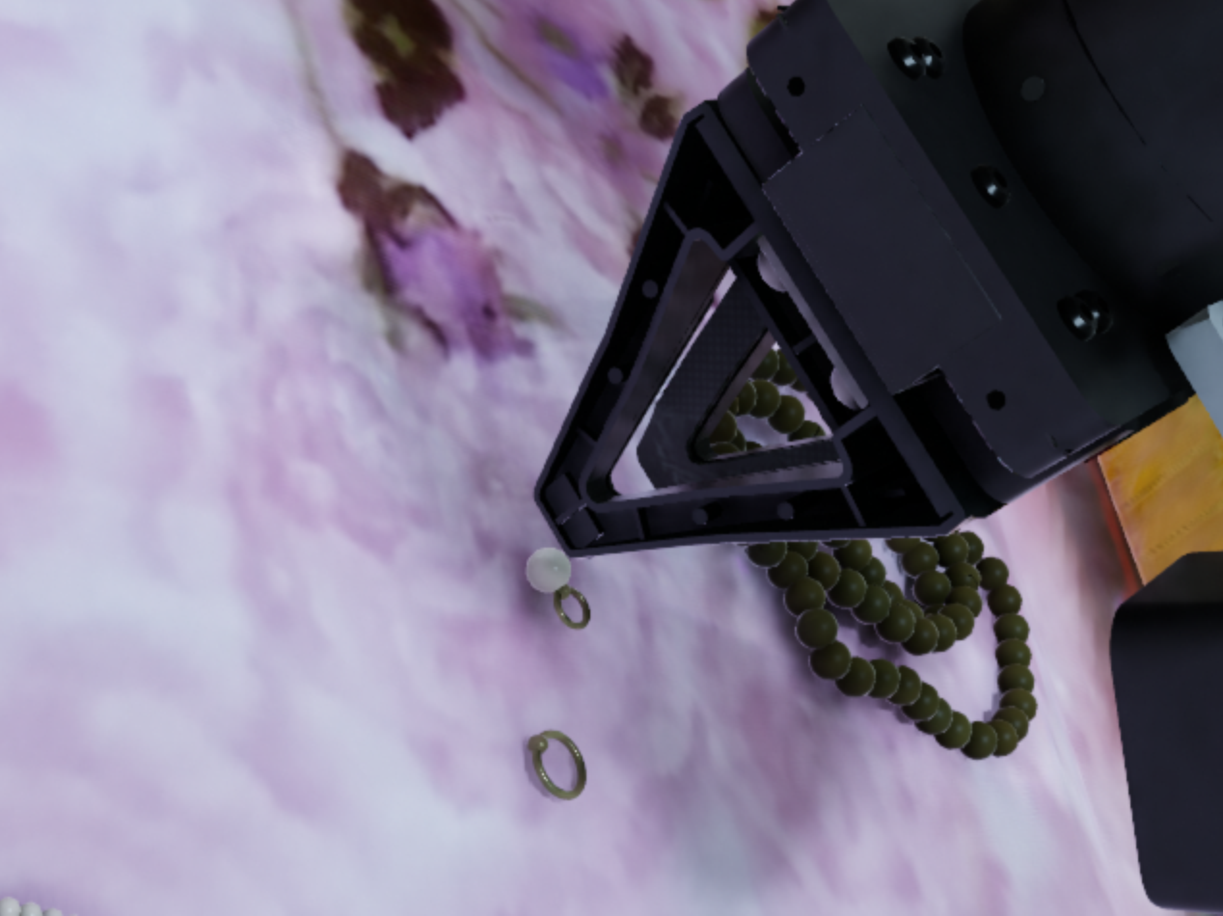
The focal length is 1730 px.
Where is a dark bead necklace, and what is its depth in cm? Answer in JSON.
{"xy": [803, 592], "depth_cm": 35.9}
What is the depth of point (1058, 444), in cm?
20.2
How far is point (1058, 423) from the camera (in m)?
0.200
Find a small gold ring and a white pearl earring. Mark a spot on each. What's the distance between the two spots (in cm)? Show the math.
Small gold ring: pixel (537, 747), depth ≈ 29.1 cm
White pearl earring: pixel (543, 567), depth ≈ 30.8 cm
Offset in the image plane ≈ 2.9 cm
Depth offset = 30.8 − 29.1 = 1.7 cm
Total distance = √(offset in the image plane² + depth offset²) = √(2.9² + 1.7²) = 3.4 cm
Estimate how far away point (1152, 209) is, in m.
0.213
